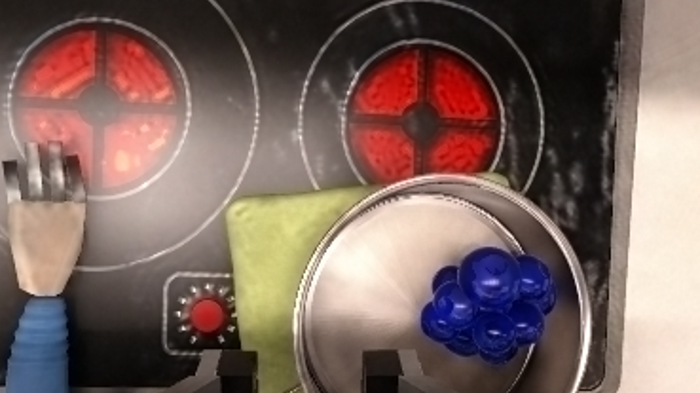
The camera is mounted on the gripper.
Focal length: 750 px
Question: What left/right and up/down correction puts the fork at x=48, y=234 dead ahead of the jaws?
(A) left: 89 millimetres and down: 22 millimetres
(B) right: 89 millimetres and down: 22 millimetres
(C) left: 89 millimetres and up: 22 millimetres
(D) right: 89 millimetres and up: 22 millimetres
Answer: (C)

Question: how much the gripper must go left-right, up-down and front-back for touching the spot at x=653, y=245?
(A) right: 134 millimetres, up: 6 millimetres and forward: 89 millimetres
(B) left: 134 millimetres, up: 6 millimetres and forward: 89 millimetres
Answer: (A)

Question: In the left-right direction, how far is the spot at x=661, y=204 from the fingers?
(A) left: 136 millimetres
(B) right: 136 millimetres
Answer: (B)

Question: on the wrist cam picture how far up or down is the spot at x=661, y=204 from where the fingers aim
(A) up: 22 millimetres
(B) down: 22 millimetres
Answer: (A)

Question: Still short of the fork after the jaws advance 30 millimetres straight ahead?
(A) Yes
(B) No
Answer: (A)

Question: In the direction the gripper is pointing, how far off is the spot at x=661, y=204?
(A) 93 millimetres
(B) 60 millimetres
Answer: (A)

